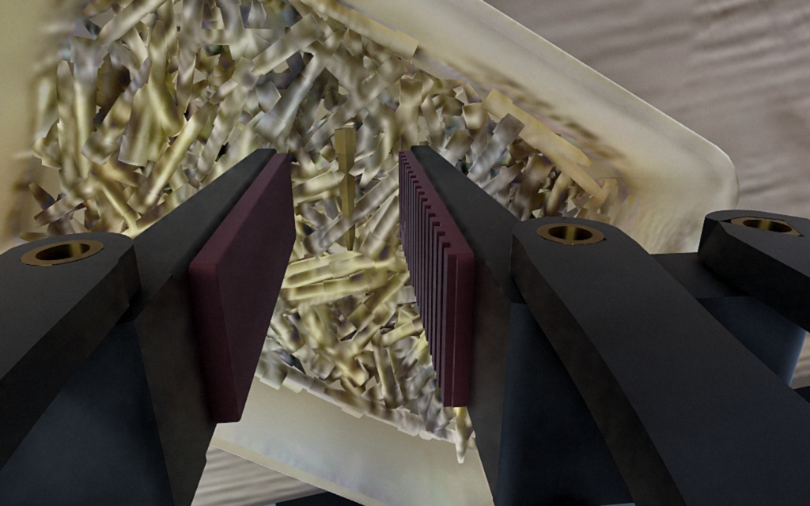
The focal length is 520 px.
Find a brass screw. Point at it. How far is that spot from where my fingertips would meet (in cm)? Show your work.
Where the fingertips would meet: pixel (346, 197), depth ≈ 12.3 cm
Brass screw: pixel (347, 134), depth ≈ 13.0 cm
Ahead = object depth - fingertip depth = 13.0 - 12.3 = 0.7 cm
Right of the fingertips ≈ 0.0 cm
Down from the fingertips ≈ -1.7 cm
Distance = √(ahead² + right² + down²) = √(0.7² + 0.0² + (-1.7)²) = 1.8 cm
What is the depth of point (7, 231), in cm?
13.6
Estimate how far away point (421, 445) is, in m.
0.163
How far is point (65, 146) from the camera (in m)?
0.128
